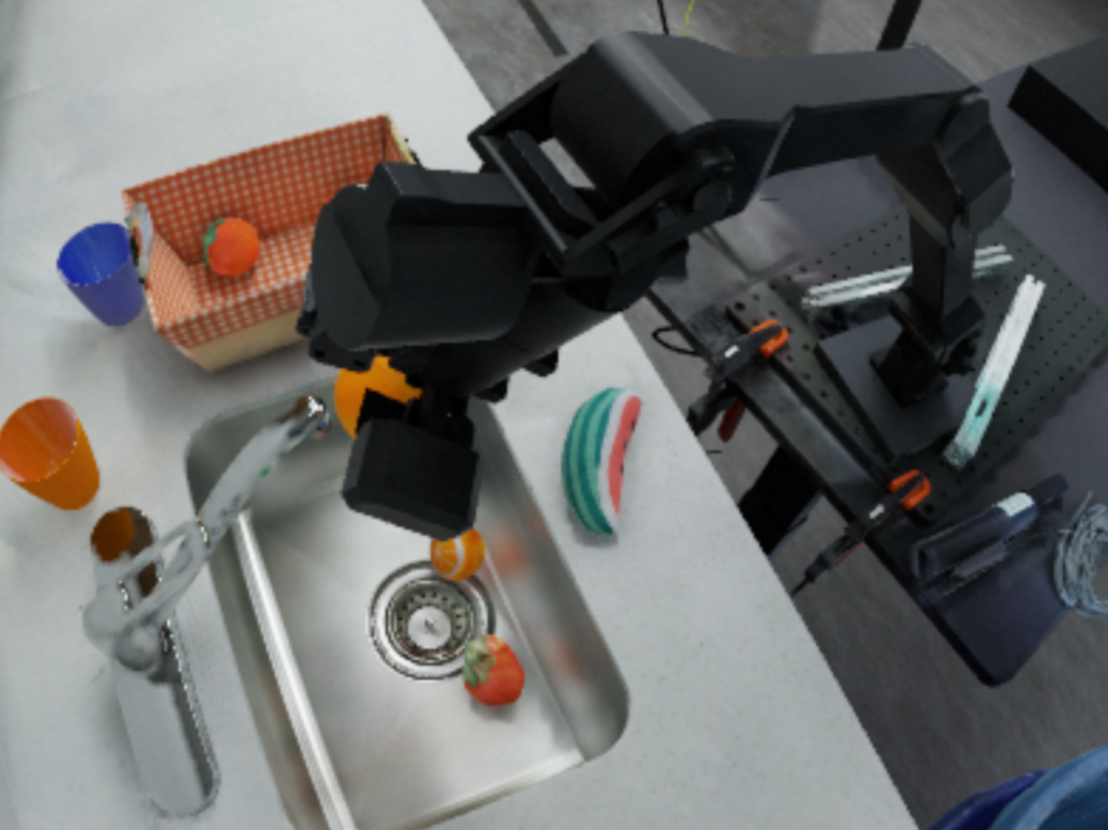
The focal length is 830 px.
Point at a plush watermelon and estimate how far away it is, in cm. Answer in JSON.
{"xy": [613, 420], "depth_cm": 65.4}
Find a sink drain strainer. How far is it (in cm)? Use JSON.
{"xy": [423, 635], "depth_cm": 76.9}
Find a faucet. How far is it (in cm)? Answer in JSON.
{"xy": [154, 740], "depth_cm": 51.0}
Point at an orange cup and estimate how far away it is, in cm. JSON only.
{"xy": [58, 477], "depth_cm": 55.3}
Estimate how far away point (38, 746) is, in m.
0.506
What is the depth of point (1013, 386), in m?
0.817
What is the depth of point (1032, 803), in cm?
57.7
